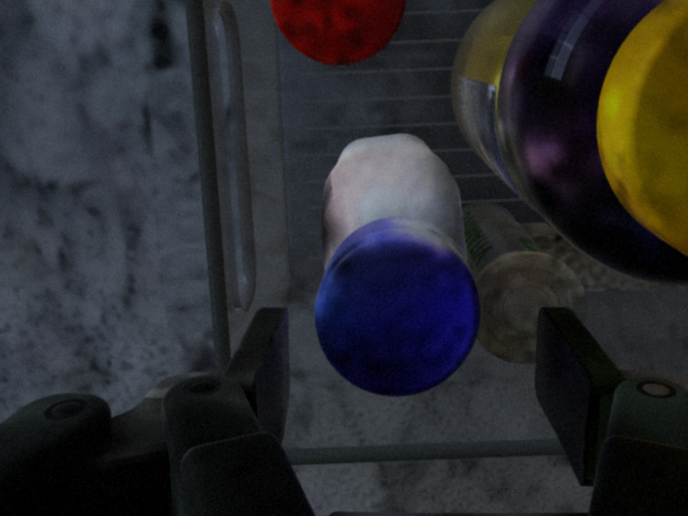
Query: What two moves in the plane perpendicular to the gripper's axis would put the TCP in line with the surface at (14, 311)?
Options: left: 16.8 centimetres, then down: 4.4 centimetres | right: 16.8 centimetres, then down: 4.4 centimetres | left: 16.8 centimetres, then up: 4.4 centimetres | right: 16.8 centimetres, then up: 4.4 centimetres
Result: left: 16.8 centimetres, then down: 4.4 centimetres
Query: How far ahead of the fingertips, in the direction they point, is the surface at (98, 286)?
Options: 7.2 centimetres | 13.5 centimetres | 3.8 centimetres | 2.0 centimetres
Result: 13.5 centimetres
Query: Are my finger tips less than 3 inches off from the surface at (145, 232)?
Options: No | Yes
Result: No
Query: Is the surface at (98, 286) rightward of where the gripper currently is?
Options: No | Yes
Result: No
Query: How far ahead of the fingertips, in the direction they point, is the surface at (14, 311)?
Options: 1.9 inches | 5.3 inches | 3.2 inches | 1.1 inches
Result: 5.3 inches
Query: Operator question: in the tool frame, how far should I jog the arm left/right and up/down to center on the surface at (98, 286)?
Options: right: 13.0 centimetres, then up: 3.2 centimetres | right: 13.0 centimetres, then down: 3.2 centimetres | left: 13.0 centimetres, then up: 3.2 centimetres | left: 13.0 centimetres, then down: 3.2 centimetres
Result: left: 13.0 centimetres, then down: 3.2 centimetres
